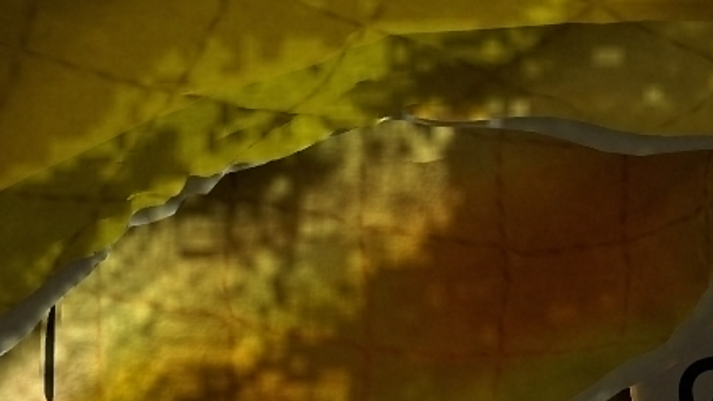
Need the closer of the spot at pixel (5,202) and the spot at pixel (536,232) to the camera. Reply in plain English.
Comparing how far the spot at pixel (5,202) and the spot at pixel (536,232) are from the camera, the nearer is the spot at pixel (5,202).

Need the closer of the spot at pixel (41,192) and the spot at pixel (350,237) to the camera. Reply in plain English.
Comparing how far the spot at pixel (41,192) and the spot at pixel (350,237) are from the camera, the nearer is the spot at pixel (41,192).

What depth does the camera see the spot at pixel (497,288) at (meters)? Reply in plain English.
The spot at pixel (497,288) appears at a camera distance of 0.21m.

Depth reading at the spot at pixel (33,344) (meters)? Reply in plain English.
In camera coordinates, the spot at pixel (33,344) has a depth of 0.19m.

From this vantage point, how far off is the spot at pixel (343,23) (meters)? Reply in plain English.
Along the camera's viewing axis, the spot at pixel (343,23) is 0.19m out.

